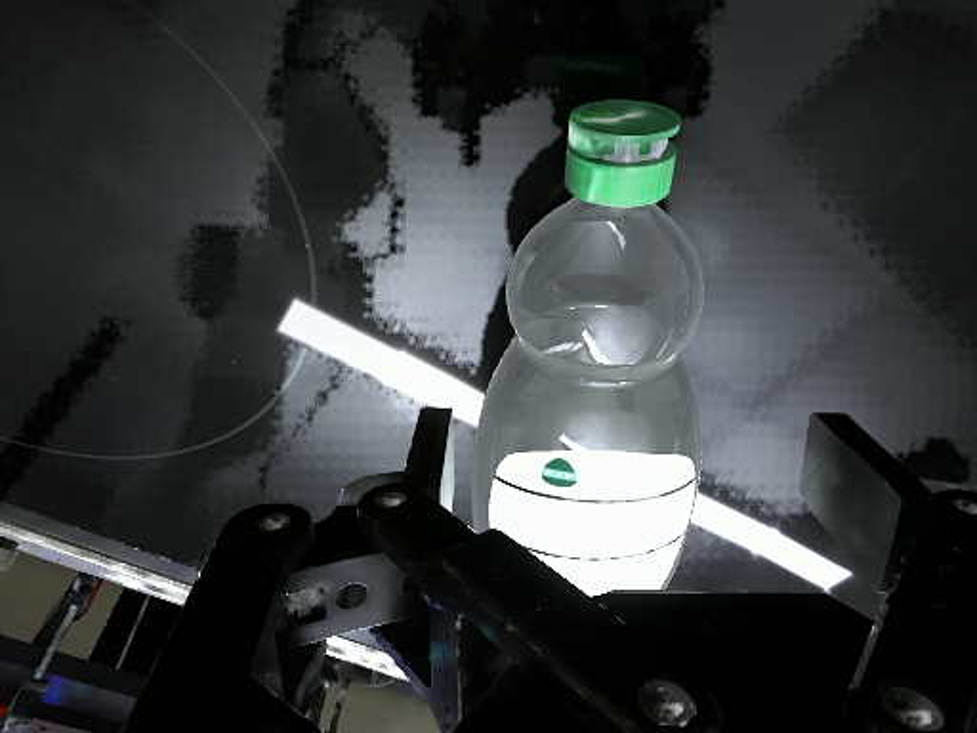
The gap from the gripper tips to the spot at x=2, y=262 is around 22.6 cm.
Relative to where the gripper currently aims, the spot at x=218, y=455 lies 15.5 cm left and 7.1 cm down.
The lateral offset of the spot at x=498, y=209 from the gripper fingertips is 3.1 cm left.
The along-axis distance from the fingertips to the spot at x=498, y=209 works out to 7.9 cm.
Ignoring sideways offset, the spot at x=218, y=455 is ahead of the fingertips along the gripper's pointing direction by 11.1 cm.
